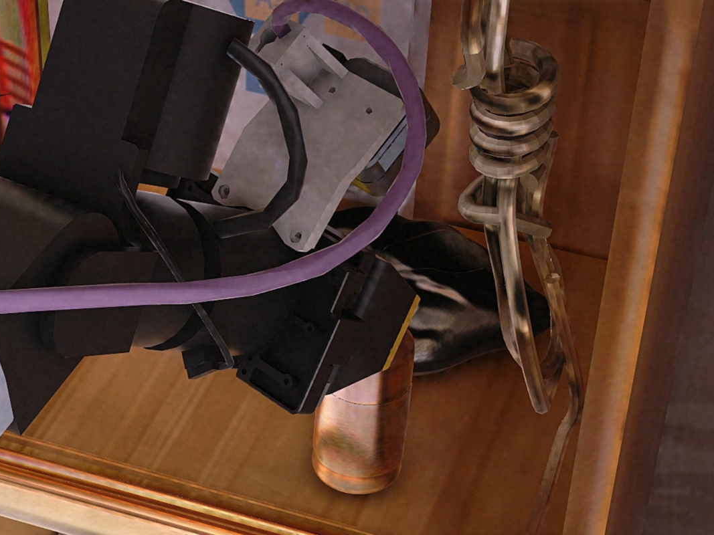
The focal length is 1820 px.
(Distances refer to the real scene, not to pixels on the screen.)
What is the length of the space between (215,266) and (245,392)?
0.23 m

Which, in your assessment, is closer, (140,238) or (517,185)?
(140,238)

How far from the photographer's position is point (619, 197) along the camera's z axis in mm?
631

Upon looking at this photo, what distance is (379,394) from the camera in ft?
2.60

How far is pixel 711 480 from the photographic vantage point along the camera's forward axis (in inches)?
42.31

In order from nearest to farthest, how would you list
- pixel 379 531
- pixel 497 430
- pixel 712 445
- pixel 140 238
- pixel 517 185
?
1. pixel 140 238
2. pixel 517 185
3. pixel 379 531
4. pixel 497 430
5. pixel 712 445

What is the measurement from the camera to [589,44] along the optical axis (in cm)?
90.8

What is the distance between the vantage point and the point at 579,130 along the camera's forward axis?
93.9 centimetres

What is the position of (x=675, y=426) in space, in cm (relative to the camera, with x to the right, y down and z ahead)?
(18.6, 9.3, 106.0)

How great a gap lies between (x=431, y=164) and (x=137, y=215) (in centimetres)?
40.2

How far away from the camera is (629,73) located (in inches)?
35.85

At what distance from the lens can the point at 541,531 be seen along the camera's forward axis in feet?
2.68

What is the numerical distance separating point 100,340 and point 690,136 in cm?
23.5

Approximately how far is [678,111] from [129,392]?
1.206 ft

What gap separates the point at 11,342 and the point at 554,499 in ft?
1.18

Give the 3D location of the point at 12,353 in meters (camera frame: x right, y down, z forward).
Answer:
(-0.103, 0.026, 0.545)

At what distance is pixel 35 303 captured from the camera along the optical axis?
0.53 m

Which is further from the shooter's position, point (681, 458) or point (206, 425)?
point (681, 458)

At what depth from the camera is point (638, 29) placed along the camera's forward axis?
89.5cm

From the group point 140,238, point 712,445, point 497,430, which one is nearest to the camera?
point 140,238

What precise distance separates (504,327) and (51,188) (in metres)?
0.20

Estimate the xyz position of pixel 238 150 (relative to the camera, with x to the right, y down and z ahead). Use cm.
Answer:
(-4.6, -4.6, 71.0)

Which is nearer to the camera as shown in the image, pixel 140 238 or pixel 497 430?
pixel 140 238
